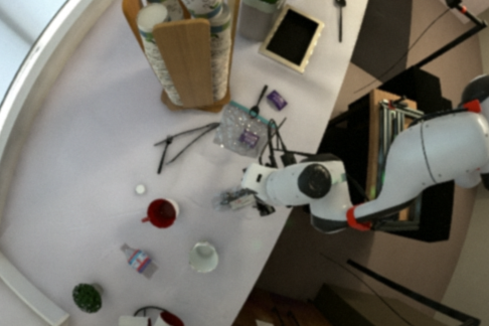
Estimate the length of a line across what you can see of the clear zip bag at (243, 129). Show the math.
Real size ≈ 12.3 cm
Edges: (233, 151), (249, 117)
Size in the image = √((249 - 233)² + (151 - 117)²) = 38 px
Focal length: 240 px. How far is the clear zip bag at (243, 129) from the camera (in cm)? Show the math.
Depth = focal length · real size / size in the image = 240 · 12.3 / 38 = 77.7 cm
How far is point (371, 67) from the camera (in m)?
1.961
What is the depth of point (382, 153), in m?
0.873
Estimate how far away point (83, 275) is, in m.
0.604
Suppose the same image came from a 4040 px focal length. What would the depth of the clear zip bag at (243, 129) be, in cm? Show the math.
Depth = focal length · real size / size in the image = 4040 · 12.3 / 38 = 1307.7 cm
